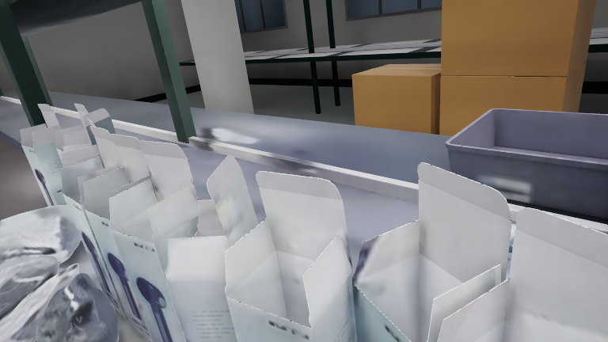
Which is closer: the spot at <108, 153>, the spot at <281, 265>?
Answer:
spot at <281, 265>
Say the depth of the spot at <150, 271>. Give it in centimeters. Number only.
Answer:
35.5
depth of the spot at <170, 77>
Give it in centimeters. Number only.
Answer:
120.9
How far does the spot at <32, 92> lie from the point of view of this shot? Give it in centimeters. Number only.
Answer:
91.8
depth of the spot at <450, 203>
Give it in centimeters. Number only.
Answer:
22.6
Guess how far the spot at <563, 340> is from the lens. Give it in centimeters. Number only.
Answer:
17.7
